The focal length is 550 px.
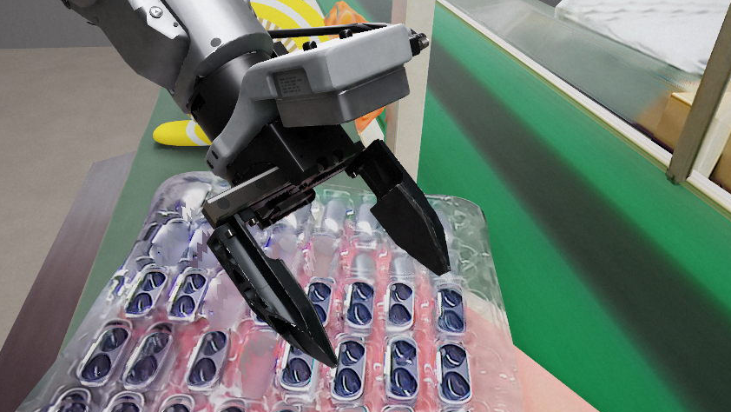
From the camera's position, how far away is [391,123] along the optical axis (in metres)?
0.69

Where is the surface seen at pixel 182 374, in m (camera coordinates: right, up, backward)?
(-0.137, -0.126, -0.403)

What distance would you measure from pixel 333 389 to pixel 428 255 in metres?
0.15

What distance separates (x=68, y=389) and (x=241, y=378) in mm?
123

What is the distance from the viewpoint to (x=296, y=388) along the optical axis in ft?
1.23

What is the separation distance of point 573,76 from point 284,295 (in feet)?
3.75

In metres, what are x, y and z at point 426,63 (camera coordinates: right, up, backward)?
(0.070, 0.164, -0.641)

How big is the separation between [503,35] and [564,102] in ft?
1.60

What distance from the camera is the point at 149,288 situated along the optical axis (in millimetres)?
483

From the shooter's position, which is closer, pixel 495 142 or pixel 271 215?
pixel 271 215

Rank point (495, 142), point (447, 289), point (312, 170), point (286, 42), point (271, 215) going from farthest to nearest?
1. point (495, 142)
2. point (286, 42)
3. point (447, 289)
4. point (271, 215)
5. point (312, 170)

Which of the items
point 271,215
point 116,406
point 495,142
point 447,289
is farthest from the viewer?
point 495,142

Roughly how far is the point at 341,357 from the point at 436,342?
80mm

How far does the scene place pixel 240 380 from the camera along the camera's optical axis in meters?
0.41

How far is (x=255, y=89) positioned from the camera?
0.22 metres

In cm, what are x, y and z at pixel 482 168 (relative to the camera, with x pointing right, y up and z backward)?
(17.5, 5.6, -83.4)

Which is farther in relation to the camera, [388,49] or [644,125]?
[644,125]

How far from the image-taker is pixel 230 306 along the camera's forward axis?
0.49 meters

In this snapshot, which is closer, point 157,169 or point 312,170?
point 312,170

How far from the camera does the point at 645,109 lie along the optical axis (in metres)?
1.05

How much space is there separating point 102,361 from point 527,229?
0.50m

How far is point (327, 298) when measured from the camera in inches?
18.33

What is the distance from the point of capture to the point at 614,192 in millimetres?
784
